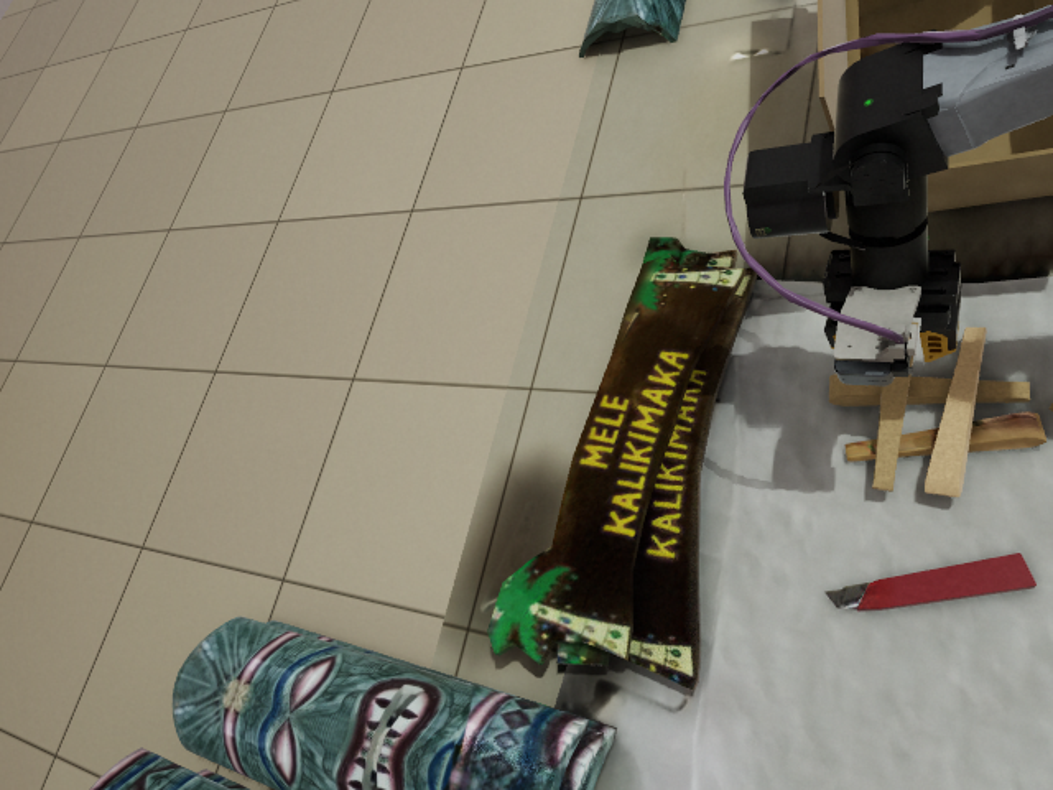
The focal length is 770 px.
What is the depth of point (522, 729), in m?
0.745
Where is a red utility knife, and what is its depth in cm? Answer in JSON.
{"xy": [1011, 570], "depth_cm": 69.0}
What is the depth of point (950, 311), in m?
0.633
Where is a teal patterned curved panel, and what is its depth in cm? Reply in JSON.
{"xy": [570, 777], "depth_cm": 71.5}
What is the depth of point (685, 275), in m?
0.932
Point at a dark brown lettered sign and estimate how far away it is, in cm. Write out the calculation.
Pixel: (654, 361)
Opposite edges: (558, 643), (675, 260)
Apparent span = √((675 − 558)² + (643 − 260)²) = 400 px
Actual span ≈ 46.8 cm
Distance from the camera = focal length × actual span / apparent span = 770 × 46.8 / 400 = 90.1 cm
